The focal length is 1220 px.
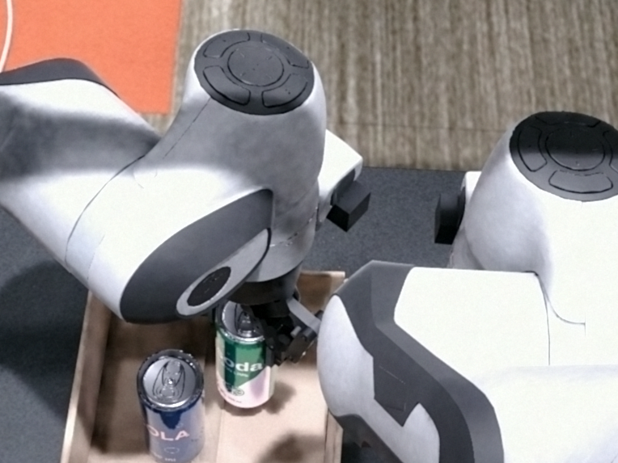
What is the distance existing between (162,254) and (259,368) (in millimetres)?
331

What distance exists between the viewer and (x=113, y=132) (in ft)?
2.277

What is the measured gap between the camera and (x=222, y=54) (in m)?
0.685

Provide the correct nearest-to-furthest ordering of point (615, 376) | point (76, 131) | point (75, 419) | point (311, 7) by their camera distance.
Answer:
1. point (615, 376)
2. point (76, 131)
3. point (75, 419)
4. point (311, 7)

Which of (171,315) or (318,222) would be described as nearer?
(171,315)

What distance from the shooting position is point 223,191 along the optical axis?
679mm

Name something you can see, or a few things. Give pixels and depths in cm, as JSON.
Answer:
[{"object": "blue can", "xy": [167, 411], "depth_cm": 94.6}]

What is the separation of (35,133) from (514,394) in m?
0.347

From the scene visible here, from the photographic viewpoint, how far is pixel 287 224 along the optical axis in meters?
0.767

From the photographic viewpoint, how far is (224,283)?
2.331 feet

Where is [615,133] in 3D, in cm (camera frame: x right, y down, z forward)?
(16.5, -5.3, 65.1)

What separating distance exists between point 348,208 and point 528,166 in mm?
234

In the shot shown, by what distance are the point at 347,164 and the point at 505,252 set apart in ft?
0.632

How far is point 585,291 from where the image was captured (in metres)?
0.621

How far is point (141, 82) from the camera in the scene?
2.131 metres

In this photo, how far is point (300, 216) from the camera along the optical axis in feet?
2.533

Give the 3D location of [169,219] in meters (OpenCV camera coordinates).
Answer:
(-0.076, -0.007, 0.666)

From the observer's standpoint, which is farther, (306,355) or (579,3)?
(579,3)
